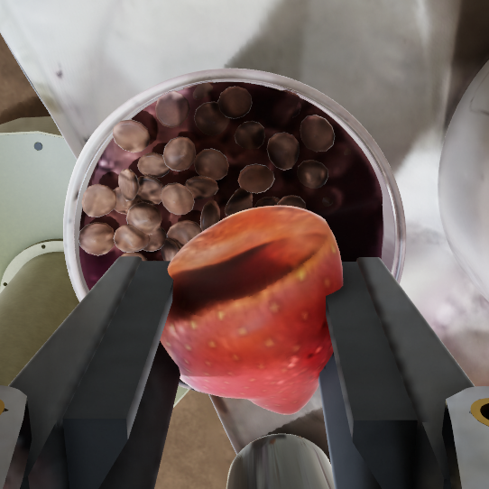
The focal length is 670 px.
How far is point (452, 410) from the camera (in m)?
0.070
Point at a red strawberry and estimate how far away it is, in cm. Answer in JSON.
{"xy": [250, 346], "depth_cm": 11.3}
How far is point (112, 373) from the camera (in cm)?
8.9
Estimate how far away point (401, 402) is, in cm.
8.2
